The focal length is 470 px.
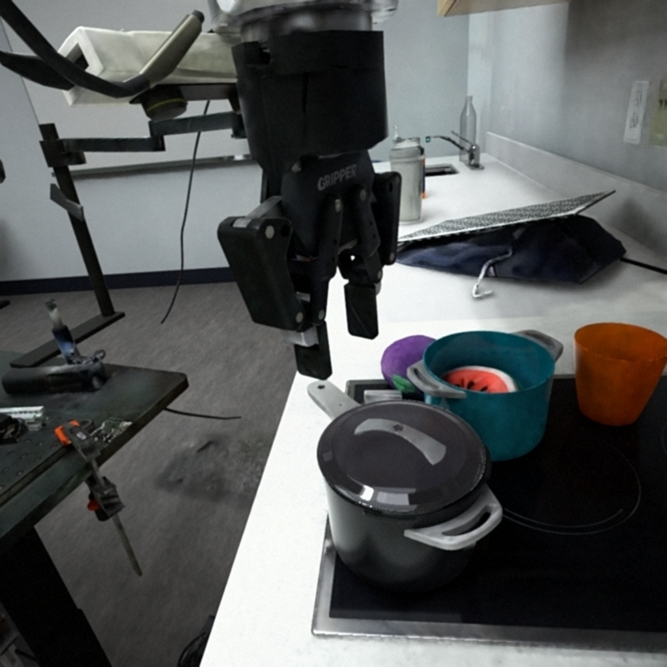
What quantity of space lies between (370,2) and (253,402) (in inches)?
79.34

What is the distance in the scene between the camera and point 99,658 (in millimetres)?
757

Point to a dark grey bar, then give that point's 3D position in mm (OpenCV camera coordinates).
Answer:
(27, 383), at (-508, 84, 778)

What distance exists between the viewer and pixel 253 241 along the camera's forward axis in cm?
20.4

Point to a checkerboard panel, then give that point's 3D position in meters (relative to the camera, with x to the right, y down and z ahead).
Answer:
[555, 212], at (0.376, -0.206, 0.793)

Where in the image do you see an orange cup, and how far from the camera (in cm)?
(603,372), 41.7 cm

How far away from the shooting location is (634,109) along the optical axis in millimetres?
952

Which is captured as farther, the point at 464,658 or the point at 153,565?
the point at 153,565

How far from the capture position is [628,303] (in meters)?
0.689

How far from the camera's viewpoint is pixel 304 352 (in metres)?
0.273

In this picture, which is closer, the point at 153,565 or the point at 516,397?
the point at 516,397

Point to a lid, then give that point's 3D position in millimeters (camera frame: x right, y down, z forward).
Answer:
(391, 471), at (36, 86, 293)

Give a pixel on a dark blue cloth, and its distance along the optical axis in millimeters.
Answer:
[547,250], 737 millimeters

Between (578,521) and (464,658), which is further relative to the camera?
(578,521)

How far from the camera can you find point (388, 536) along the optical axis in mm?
283

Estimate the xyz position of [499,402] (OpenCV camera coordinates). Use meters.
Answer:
(0.133, 0.055, 0.377)

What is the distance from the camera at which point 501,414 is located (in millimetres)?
382

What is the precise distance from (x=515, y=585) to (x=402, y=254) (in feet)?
2.388

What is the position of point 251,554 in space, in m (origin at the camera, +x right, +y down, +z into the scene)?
(-0.064, 0.170, 0.361)

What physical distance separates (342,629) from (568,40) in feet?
5.056

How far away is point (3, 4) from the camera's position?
0.125 meters

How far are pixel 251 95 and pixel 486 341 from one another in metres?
0.344
